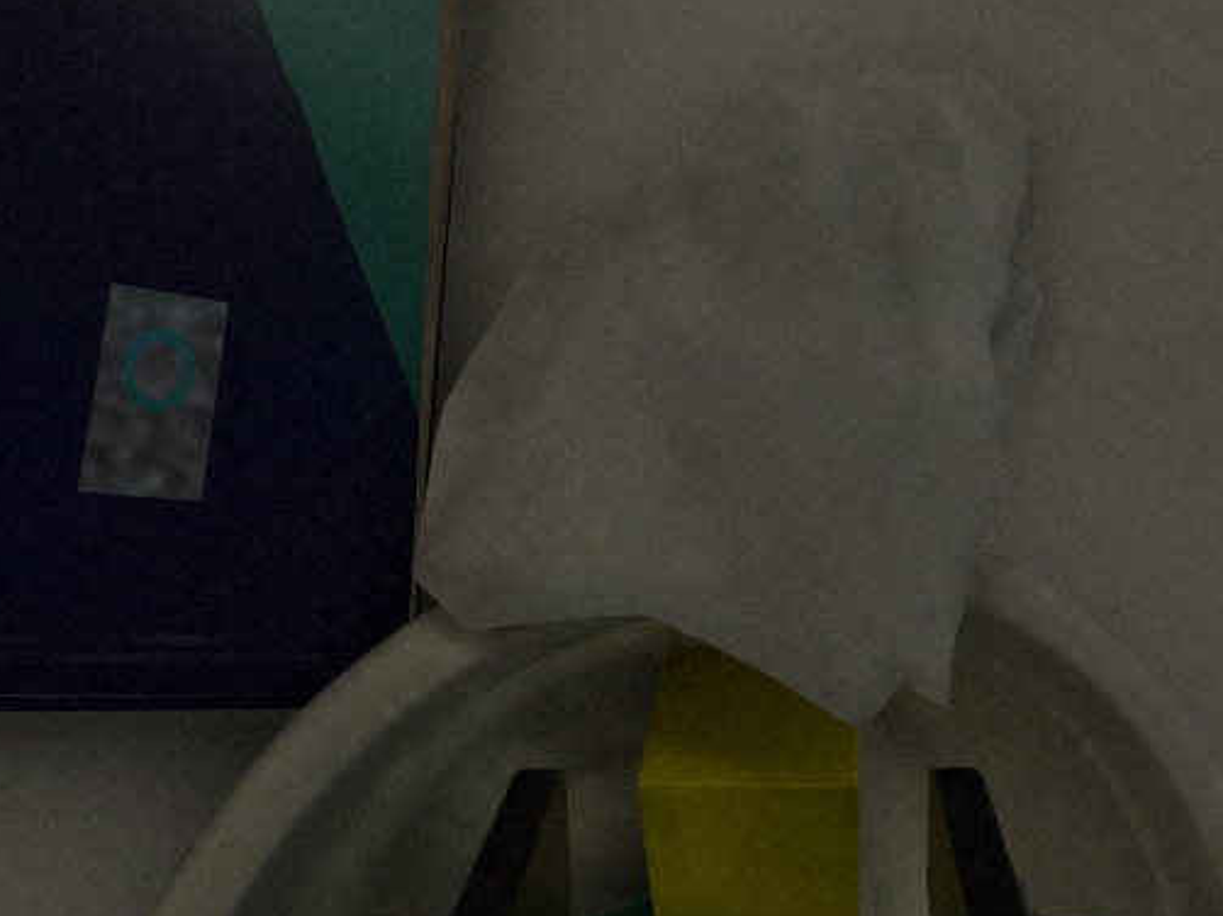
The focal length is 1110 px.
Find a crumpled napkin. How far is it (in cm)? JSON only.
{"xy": [873, 305], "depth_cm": 13.8}
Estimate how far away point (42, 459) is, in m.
0.132
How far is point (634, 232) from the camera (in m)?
0.139
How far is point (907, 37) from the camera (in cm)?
21.8
